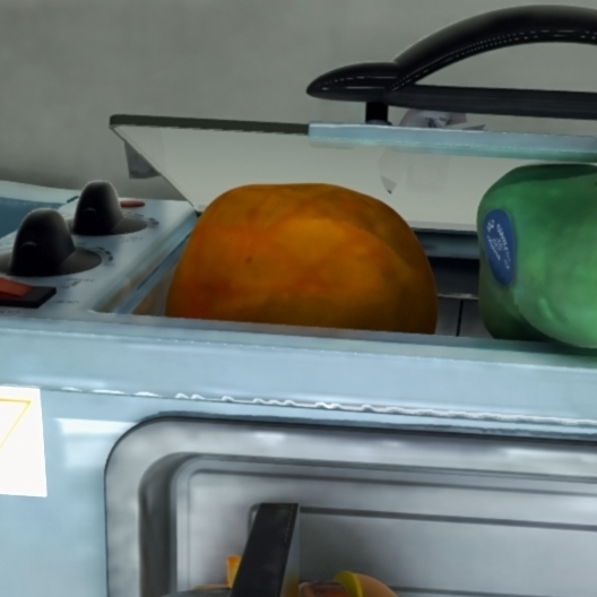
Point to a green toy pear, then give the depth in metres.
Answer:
(546, 250), 0.209 metres

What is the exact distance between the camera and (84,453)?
23.1 centimetres

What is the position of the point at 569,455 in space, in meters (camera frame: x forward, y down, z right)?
(0.215, 0.039, 0.068)

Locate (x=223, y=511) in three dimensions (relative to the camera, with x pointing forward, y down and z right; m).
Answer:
(0.242, 0.059, -0.021)

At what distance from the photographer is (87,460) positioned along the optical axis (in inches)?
9.13

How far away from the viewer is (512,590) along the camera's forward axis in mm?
240

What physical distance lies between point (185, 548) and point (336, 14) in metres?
0.247

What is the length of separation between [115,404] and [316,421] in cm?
5.2

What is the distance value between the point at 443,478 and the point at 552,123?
0.218 m

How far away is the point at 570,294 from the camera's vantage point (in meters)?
0.201

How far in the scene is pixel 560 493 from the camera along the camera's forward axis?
0.758 ft

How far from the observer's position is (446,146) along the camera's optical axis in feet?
0.740

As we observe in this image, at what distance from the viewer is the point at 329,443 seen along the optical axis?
0.725 ft

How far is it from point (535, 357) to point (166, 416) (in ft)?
0.312

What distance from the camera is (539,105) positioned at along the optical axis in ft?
0.744

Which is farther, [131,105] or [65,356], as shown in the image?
[131,105]

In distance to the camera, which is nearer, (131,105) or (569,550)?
(569,550)
